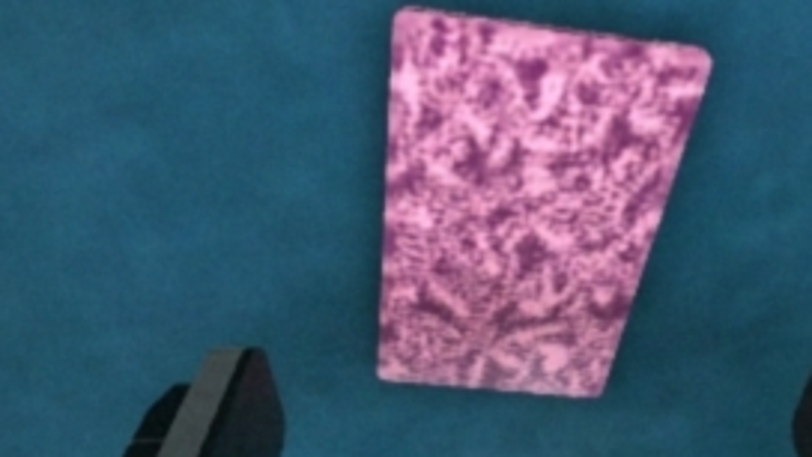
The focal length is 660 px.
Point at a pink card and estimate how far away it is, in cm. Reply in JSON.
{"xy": [514, 147], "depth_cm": 12.7}
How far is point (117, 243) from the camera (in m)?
0.145
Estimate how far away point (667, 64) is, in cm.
11.8
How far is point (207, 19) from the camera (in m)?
0.117
